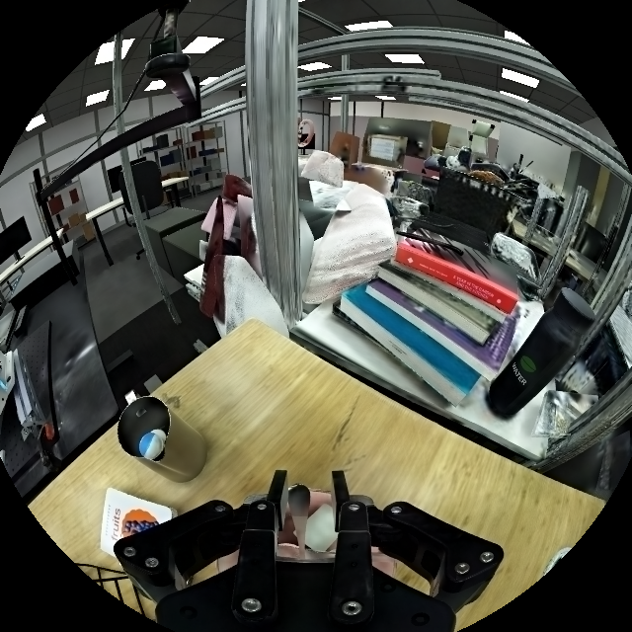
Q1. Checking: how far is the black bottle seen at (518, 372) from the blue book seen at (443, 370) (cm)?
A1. Approximately 12.9 centimeters

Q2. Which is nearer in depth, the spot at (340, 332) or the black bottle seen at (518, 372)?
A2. The black bottle seen at (518, 372)

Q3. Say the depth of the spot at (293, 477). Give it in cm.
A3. Approximately 21.8 centimeters

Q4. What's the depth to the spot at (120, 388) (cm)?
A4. Approximately 104.7 centimeters

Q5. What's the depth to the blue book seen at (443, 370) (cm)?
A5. Approximately 30.5 centimeters

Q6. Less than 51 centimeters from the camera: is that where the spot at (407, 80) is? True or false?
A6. True

